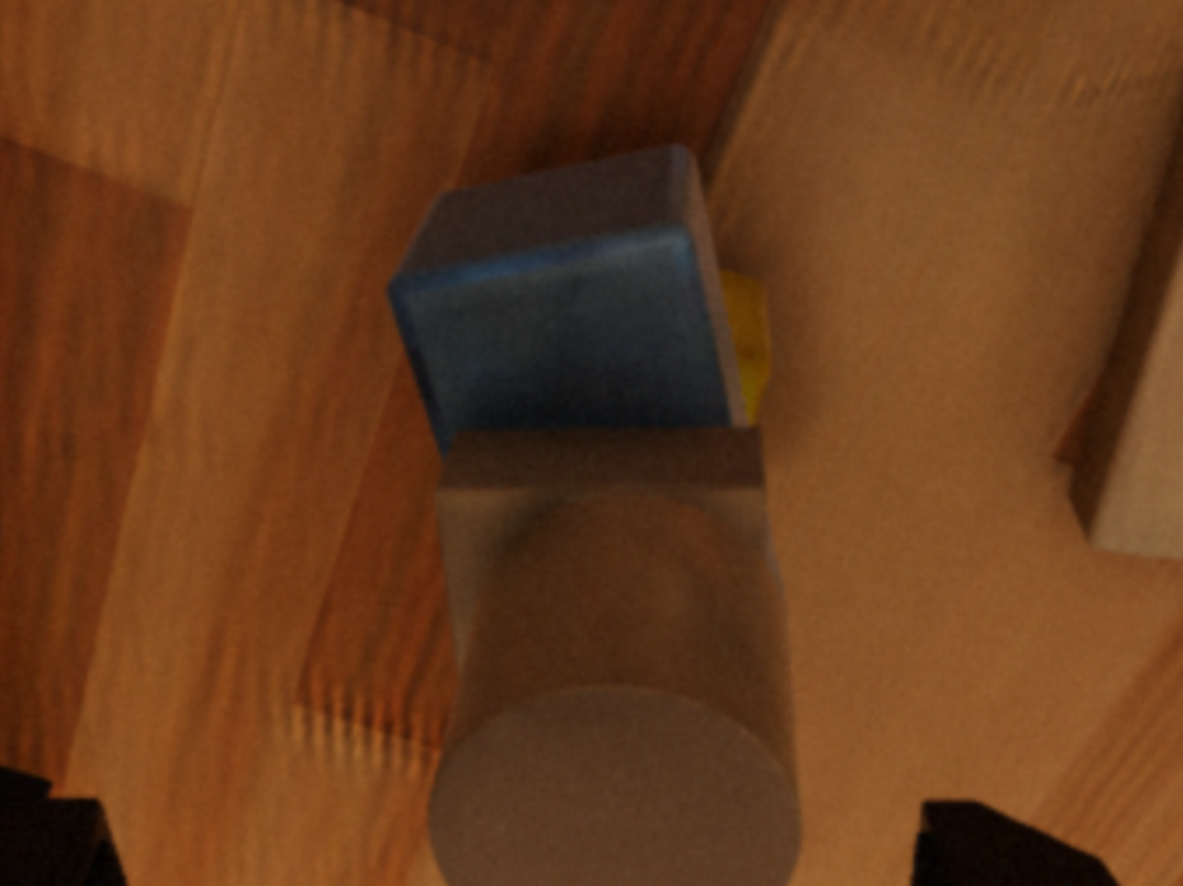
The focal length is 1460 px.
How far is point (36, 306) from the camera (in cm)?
19.9
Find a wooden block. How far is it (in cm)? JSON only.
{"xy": [505, 492], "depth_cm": 13.1}
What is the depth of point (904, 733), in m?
0.238
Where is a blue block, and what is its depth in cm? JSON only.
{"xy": [498, 320], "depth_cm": 13.7}
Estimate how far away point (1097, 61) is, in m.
0.180
